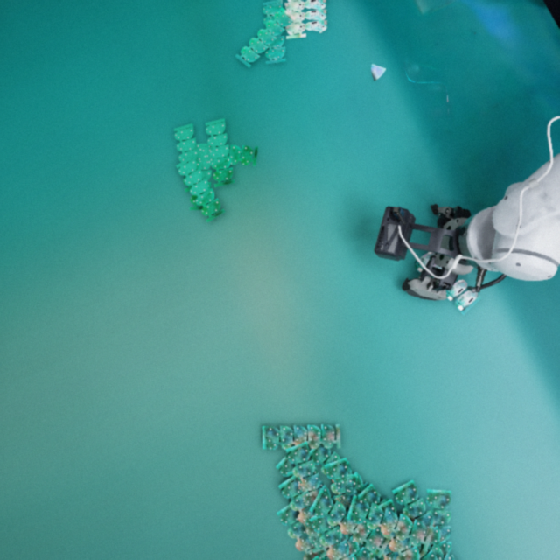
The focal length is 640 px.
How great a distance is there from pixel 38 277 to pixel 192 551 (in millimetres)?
517

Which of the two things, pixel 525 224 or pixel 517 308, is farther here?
pixel 517 308

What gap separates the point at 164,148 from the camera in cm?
109.3

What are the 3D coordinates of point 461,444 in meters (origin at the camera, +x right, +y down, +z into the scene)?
(0.263, 0.239, 0.920)

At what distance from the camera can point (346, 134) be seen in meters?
1.039

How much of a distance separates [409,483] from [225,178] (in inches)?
21.91

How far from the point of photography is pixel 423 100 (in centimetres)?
102.7

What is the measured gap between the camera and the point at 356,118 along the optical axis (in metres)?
1.041

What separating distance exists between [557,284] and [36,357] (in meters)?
0.835

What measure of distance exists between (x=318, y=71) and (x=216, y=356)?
50.3 cm

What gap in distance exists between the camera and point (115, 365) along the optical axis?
3.398 ft

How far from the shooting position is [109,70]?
1141 mm

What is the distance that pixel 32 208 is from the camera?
43.95 inches

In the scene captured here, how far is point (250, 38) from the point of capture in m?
1.102

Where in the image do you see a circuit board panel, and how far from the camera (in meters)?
(292, 5), 1.097 meters

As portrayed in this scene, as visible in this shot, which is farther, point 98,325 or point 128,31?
point 128,31

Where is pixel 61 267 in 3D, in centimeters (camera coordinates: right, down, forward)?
(-37.2, -2.2, 108.5)

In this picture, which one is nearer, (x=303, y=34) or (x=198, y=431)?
(x=198, y=431)
